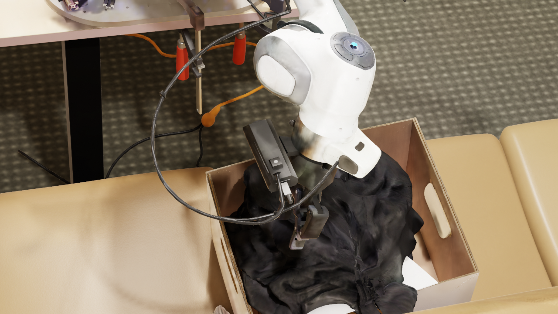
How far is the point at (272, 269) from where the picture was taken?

2.10 m

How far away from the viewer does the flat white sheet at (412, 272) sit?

2.15 m

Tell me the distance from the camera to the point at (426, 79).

3.39 m

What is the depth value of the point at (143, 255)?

2.39 m

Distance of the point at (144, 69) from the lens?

3.33 m

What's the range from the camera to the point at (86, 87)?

2.56 m

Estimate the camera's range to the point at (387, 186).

2.22 m

